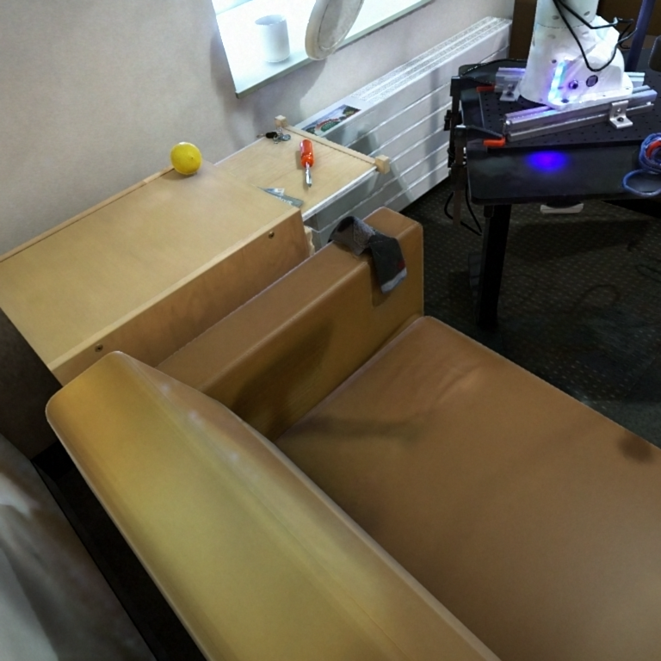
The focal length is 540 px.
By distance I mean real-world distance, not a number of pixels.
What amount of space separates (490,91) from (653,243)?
1.034 m

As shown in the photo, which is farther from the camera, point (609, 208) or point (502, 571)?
point (609, 208)

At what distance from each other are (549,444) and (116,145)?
1.135 m

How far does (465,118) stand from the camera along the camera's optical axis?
1237mm

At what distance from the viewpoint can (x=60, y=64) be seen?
3.635 ft

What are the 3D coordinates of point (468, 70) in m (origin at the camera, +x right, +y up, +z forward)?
(0.349, 0.658, 1.366)

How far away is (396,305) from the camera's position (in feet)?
3.789

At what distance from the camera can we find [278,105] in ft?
5.023

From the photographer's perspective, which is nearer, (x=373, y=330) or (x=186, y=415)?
(x=186, y=415)

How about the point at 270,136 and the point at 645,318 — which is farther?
the point at 645,318

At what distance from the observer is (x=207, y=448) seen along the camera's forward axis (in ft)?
1.893

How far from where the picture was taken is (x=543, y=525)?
2.840 feet

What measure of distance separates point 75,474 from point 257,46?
1.387 meters

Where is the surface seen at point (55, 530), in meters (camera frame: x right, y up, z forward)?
(-0.585, -0.426, 1.150)

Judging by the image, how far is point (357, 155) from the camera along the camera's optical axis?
4.153ft

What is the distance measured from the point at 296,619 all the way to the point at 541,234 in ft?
6.150

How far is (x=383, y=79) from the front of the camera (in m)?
1.739
